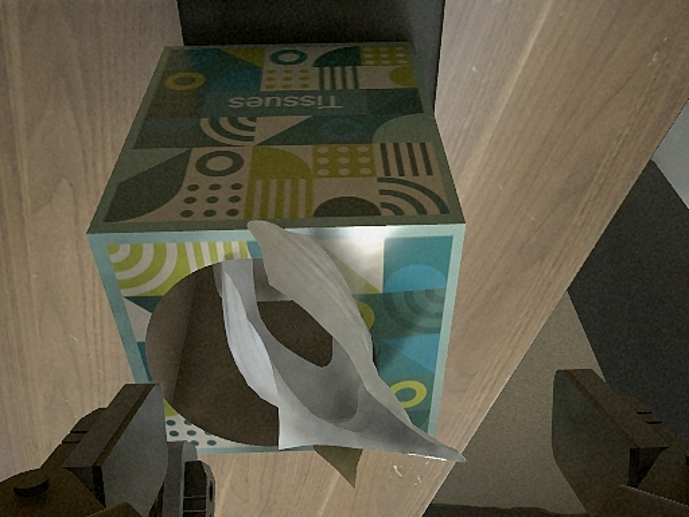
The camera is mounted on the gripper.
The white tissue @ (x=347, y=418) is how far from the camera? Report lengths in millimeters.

~249 millimeters

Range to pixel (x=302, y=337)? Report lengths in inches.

~12.0 inches

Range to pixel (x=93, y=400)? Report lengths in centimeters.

~57.1 centimeters

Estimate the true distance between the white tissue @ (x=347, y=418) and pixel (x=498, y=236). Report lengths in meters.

~0.256 meters

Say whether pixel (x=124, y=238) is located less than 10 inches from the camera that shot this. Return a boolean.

True

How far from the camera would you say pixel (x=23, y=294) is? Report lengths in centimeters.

~48.7 centimeters

